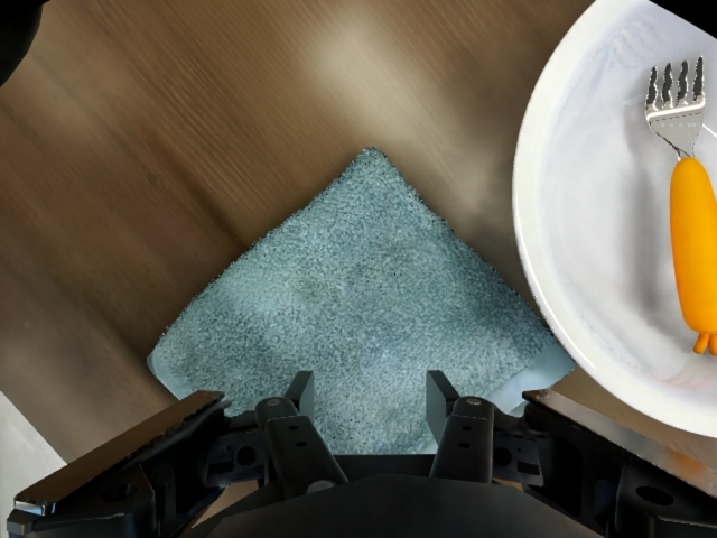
Compute the norm of the vector from the fork at (x=688, y=256) to the spot at (x=138, y=467).
The distance is about 245 millimeters.
I'd like the distance from the camera to the fork at (x=688, y=256).
About 199 millimeters from the camera.
For my depth test, please say which of the spot at (x=138, y=467) and the spot at (x=481, y=294) is the farther object.
The spot at (x=481, y=294), it's more distant.
What distance separates the spot at (x=108, y=290) from the camera?
Close to 236 millimeters.
Find the distance between the spot at (x=453, y=104) and the camera.
About 233 millimeters from the camera.
